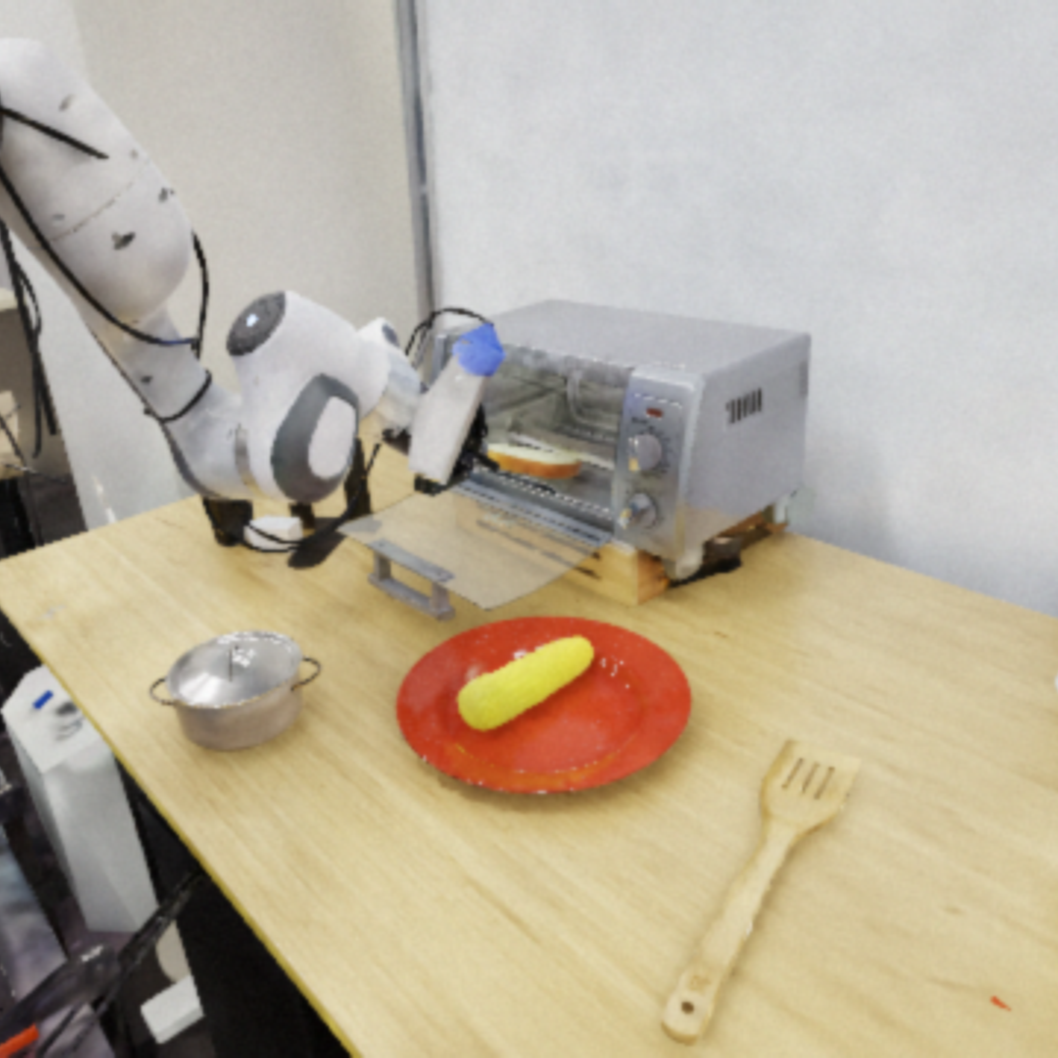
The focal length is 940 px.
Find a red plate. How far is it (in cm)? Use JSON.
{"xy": [618, 689], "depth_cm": 86.2}
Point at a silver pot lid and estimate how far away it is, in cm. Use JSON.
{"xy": [201, 683], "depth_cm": 82.9}
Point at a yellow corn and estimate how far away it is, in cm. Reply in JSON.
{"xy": [474, 703], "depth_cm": 80.3}
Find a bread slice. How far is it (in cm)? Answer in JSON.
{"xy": [568, 465], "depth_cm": 110.2}
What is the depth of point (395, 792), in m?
0.77
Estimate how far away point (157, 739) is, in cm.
85.9
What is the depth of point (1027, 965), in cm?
57.3
